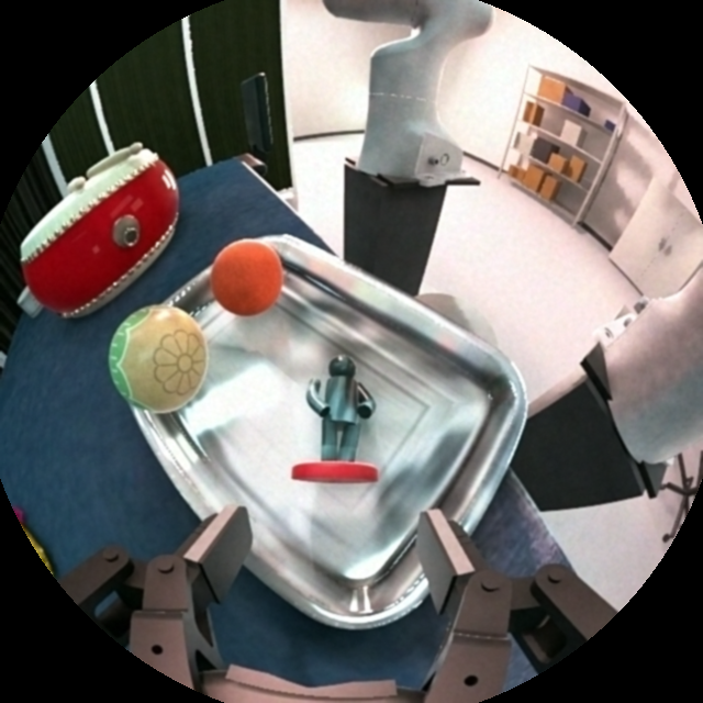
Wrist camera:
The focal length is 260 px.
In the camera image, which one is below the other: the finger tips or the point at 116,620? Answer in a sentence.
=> The point at 116,620 appears below the finger tips in the camera image.
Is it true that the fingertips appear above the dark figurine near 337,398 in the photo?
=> No.
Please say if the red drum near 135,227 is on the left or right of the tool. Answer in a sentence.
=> The red drum near 135,227 is positioned to the gripper's left.
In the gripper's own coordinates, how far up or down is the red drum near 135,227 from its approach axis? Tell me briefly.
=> Move 19.2 centimeters up.
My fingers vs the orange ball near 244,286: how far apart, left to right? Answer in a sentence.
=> Lining my fingers up with the orange ball near 244,286 takes a sideways move of 5.8 centimeters left.
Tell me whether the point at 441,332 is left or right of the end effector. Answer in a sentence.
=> Relative to the end effector, the point at 441,332 falls on the right.
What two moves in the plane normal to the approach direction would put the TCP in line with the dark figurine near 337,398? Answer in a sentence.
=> In the plane perpendicular to the gripper's axis, the tool must move to align with the dark figurine near 337,398 by 0.1 centimeters right and 4.7 centimeters up.
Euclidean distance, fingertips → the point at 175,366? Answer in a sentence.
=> From the fingertips, the distance to the point at 175,366 comes to 10.5 centimeters.
